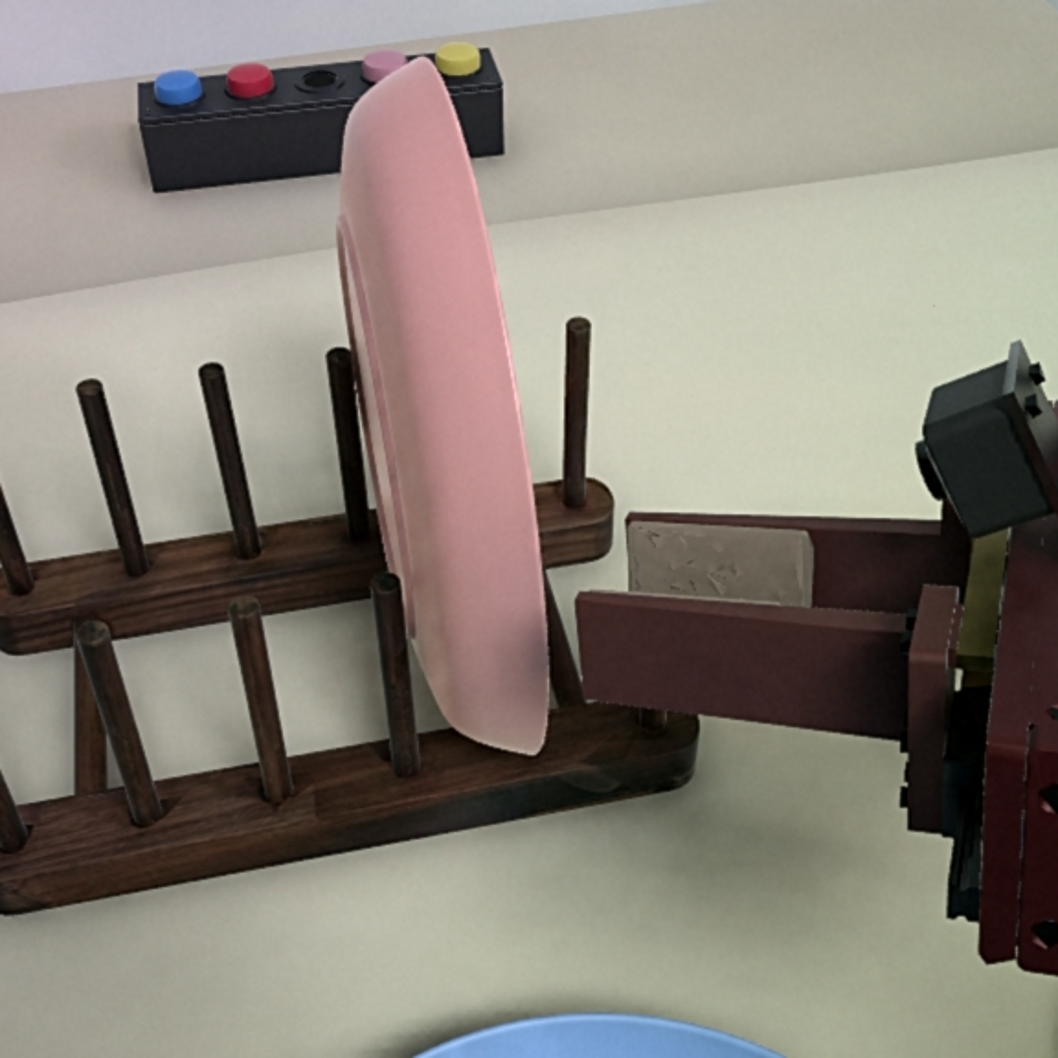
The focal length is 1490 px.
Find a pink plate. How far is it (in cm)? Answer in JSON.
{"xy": [427, 502], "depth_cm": 33.8}
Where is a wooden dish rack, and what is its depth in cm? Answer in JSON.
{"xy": [81, 866], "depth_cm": 41.8}
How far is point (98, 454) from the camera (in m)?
0.459
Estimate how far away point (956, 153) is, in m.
0.730
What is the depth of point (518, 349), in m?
0.617
